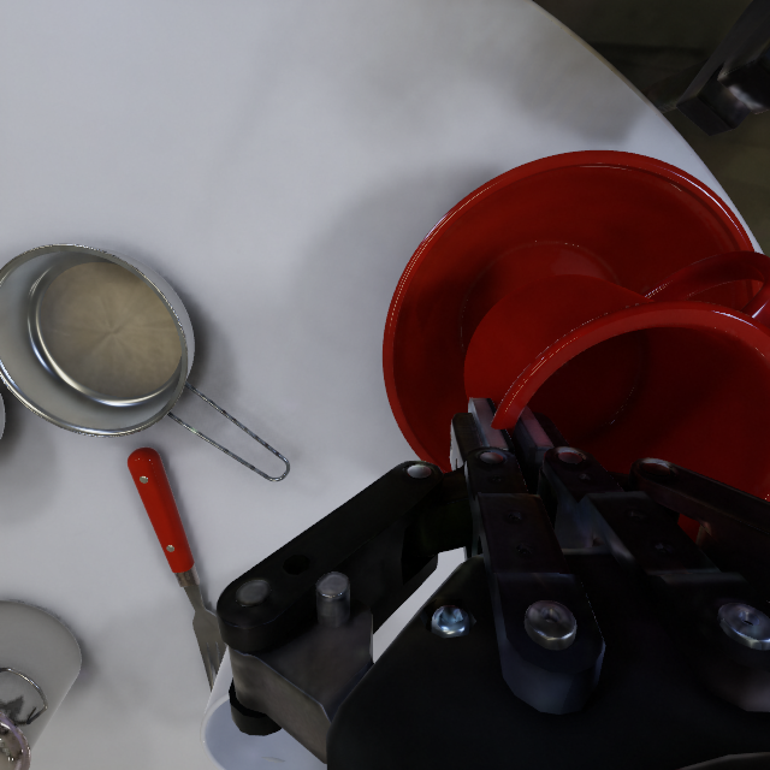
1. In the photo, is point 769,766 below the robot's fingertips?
Yes.
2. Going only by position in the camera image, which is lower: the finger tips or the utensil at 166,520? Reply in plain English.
The utensil at 166,520 is lower in the camera image.
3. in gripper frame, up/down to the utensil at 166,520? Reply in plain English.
114 millimeters down.
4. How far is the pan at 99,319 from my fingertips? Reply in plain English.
The pan at 99,319 is 220 millimeters away.
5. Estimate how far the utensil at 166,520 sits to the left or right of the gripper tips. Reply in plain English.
Should be 165 millimeters left.
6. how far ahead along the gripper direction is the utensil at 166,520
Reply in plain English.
105 millimeters.
